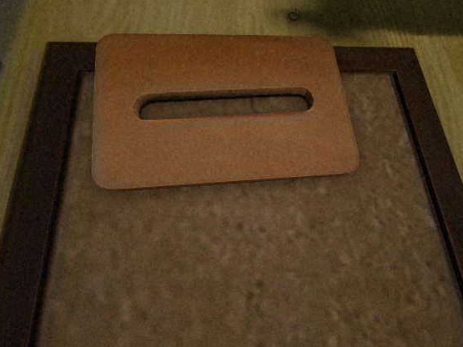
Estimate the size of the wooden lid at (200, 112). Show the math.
Physical size ≈ 17.6 cm
Edges: (93, 112), (348, 112)
Size in pixels = 348 − 93 = 255 px
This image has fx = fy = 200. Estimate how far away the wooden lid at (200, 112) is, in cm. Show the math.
Depth = focal length × physical size / size in pixels = 200 × 17.6 / 255 = 13.8 cm
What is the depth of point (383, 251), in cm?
13.4
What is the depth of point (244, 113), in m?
0.15
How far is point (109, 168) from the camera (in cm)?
12.5
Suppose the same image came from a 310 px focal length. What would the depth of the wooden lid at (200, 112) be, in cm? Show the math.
Depth = focal length × physical size / size in pixels = 310 × 17.6 / 255 = 21.4 cm
